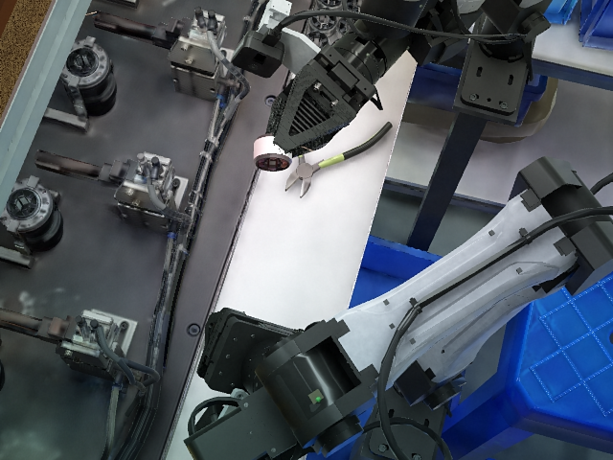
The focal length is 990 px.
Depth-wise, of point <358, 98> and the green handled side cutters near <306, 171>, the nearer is point <358, 98>.
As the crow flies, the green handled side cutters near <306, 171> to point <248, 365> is 40.1 centimeters.
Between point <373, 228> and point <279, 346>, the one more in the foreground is point <279, 346>.
